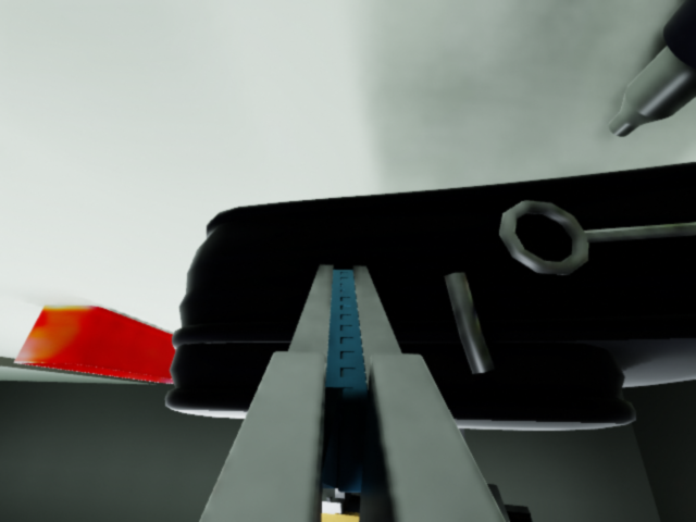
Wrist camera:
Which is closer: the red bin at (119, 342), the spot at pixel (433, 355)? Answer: The spot at pixel (433, 355) sits closer.
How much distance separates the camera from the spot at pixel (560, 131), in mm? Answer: Roughly 219 mm.
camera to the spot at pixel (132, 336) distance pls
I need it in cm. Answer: Approximately 74 cm.
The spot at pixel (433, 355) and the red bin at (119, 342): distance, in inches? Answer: About 32 in apart.
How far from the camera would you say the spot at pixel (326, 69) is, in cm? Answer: Its depth is about 18 cm.
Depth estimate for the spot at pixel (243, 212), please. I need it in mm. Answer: I'd say 112 mm.
